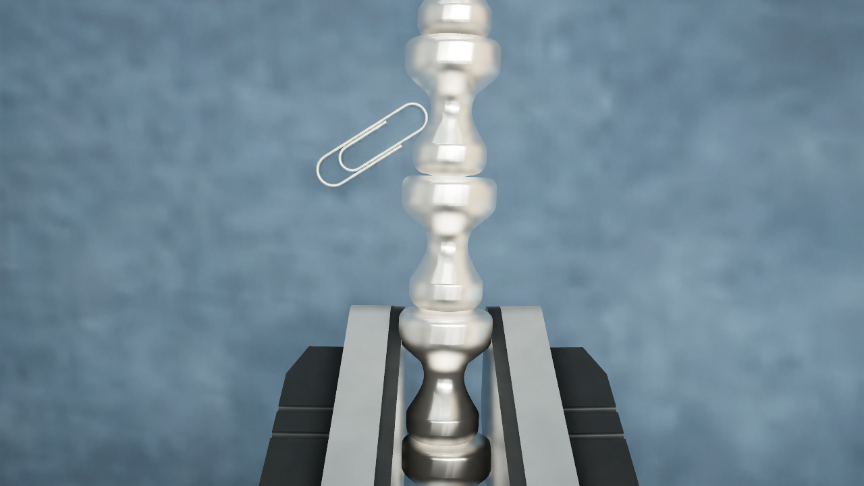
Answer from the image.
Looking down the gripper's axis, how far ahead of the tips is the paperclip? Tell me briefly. Around 90 millimetres forward.
